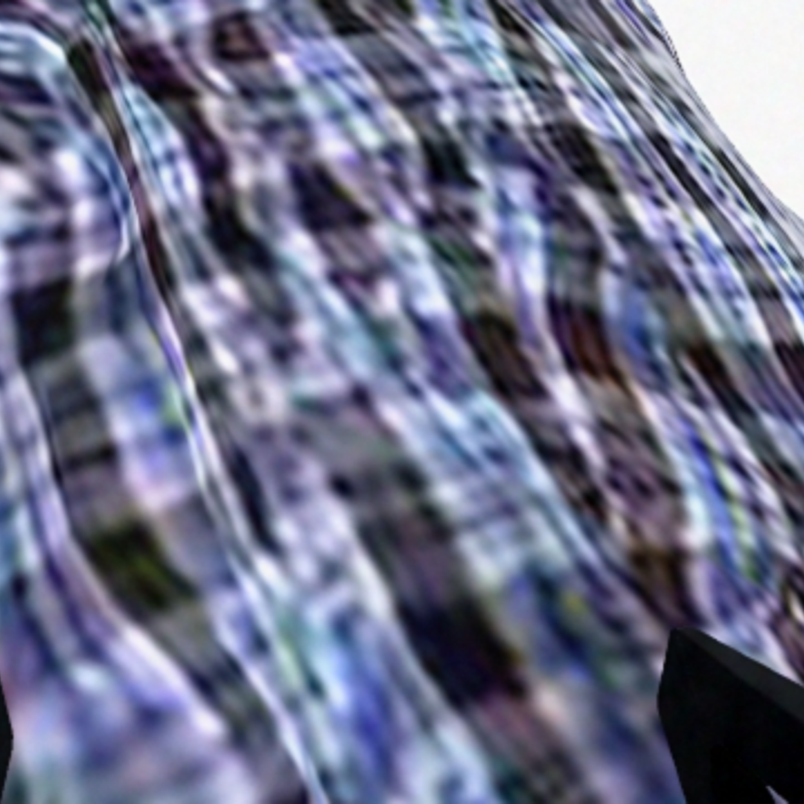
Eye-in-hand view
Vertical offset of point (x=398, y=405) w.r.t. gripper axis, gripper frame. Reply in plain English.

Just 2 mm up.

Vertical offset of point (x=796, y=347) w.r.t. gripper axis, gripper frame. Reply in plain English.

Just 14 mm up.

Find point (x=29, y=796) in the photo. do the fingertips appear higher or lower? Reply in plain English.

In the photo, the fingertips appear higher than point (x=29, y=796).

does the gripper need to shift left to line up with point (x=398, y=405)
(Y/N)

N

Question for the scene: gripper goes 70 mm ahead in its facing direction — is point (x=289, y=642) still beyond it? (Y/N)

N

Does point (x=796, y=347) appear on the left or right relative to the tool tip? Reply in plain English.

Confirmed: right.

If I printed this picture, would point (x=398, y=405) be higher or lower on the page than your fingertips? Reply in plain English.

In the picture, point (x=398, y=405) appears higher than the fingertips.

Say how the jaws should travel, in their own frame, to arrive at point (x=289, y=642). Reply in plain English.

Go 7 mm left, 31 mm down and 43 mm forward.

